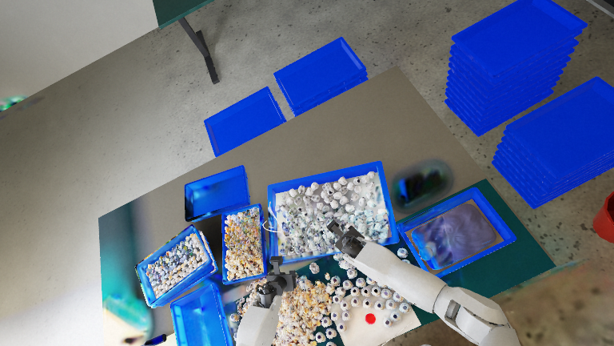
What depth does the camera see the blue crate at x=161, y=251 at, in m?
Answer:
1.67 m.
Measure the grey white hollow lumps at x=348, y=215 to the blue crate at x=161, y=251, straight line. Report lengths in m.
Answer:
0.93 m.
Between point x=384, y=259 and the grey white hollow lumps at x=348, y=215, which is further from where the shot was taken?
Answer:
The grey white hollow lumps at x=348, y=215.
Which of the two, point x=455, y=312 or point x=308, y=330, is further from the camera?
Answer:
Point x=308, y=330.
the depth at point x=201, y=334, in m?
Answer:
1.53 m.
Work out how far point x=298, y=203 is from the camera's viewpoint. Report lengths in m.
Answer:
1.64 m.
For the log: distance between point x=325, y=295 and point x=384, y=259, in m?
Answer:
0.46 m.
